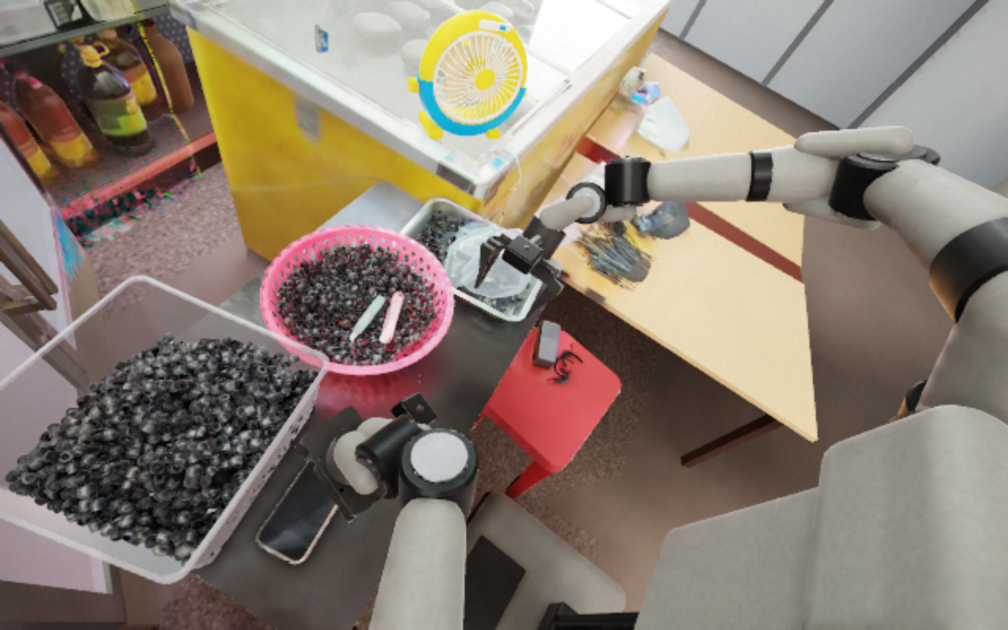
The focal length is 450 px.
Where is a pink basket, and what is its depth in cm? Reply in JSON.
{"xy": [339, 230], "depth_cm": 82.6}
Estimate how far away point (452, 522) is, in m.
0.323
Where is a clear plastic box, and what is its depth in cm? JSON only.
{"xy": [84, 364], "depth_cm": 60.1}
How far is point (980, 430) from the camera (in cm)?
29.9
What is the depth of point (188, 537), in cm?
53.3
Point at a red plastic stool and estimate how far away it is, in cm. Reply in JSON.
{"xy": [545, 429], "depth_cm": 112.2}
